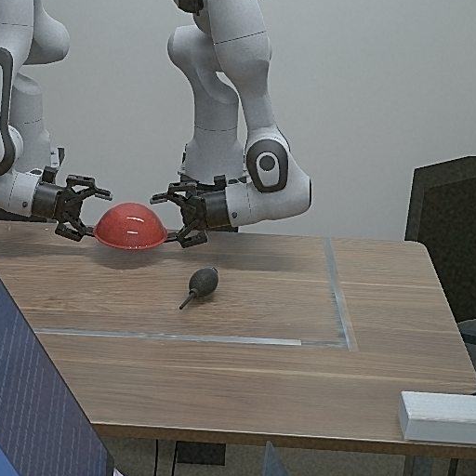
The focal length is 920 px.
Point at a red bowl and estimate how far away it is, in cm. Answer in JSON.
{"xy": [111, 228], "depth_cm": 194.3}
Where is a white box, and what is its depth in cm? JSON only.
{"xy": [449, 421], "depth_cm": 140.5}
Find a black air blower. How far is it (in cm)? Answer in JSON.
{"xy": [197, 285], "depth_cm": 179.8}
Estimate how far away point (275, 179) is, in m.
1.882
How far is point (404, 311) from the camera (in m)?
1.792
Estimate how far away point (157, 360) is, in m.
1.625
